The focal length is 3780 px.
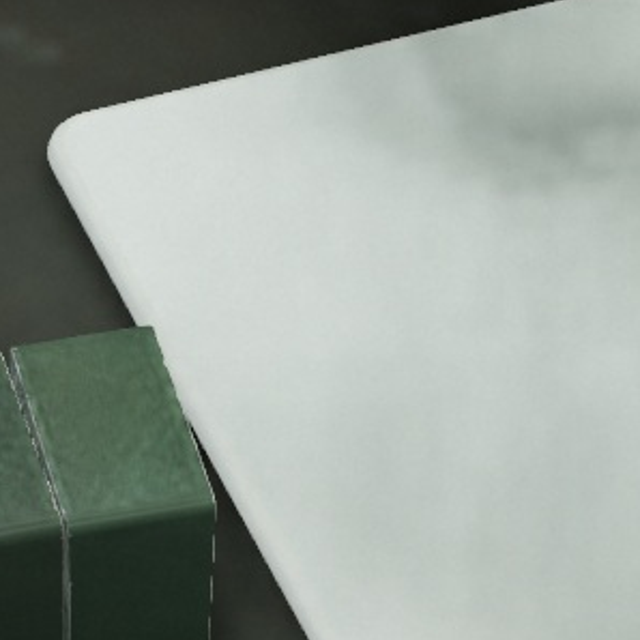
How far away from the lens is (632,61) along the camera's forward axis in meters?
0.639

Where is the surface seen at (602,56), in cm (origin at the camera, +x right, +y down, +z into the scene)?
(4.8, -4.5, 63.9)

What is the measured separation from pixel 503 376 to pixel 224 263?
0.162 ft

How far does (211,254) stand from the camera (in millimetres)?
600

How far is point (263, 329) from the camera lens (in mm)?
589

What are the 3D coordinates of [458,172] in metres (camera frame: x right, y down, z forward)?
(0.023, -0.024, 0.617)

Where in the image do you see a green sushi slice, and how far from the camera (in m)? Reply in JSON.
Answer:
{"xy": [160, 522], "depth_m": 0.518}

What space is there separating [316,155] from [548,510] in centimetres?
8.4

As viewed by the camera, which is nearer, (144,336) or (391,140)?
(144,336)

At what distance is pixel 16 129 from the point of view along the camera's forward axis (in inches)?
24.64

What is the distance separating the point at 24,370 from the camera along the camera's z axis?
0.535 m

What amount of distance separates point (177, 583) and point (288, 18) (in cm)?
15.2

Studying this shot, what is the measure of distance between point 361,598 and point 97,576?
47 millimetres

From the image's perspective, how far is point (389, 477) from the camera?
568mm

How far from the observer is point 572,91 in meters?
0.633

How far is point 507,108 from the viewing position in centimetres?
62.9
